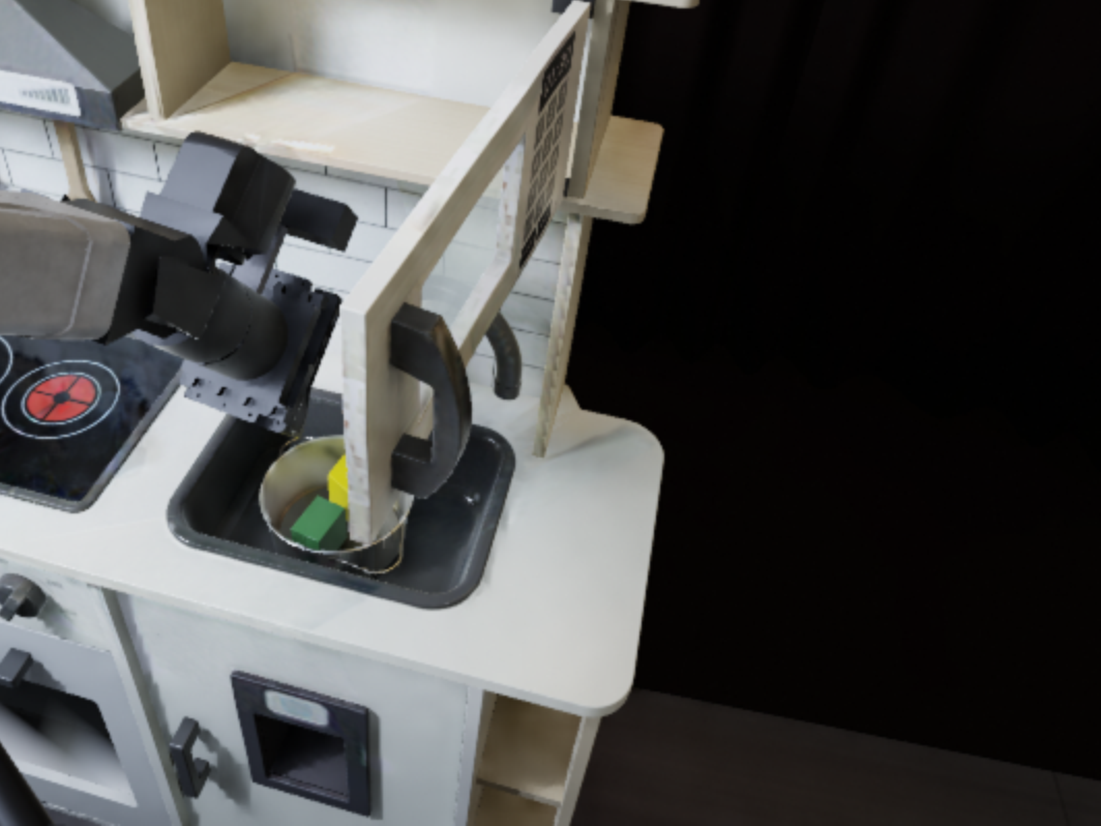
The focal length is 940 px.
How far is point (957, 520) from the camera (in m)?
1.468
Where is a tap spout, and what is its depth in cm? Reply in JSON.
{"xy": [499, 328], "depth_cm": 70.5}
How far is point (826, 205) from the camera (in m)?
1.520
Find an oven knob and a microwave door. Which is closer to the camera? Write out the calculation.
Oven knob: pixel (30, 603), depth ≈ 71.3 cm
Microwave door: pixel (493, 203), depth ≈ 45.6 cm
Compare the depths: 45.6 < 71.3
Closer: microwave door
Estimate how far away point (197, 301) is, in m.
0.480
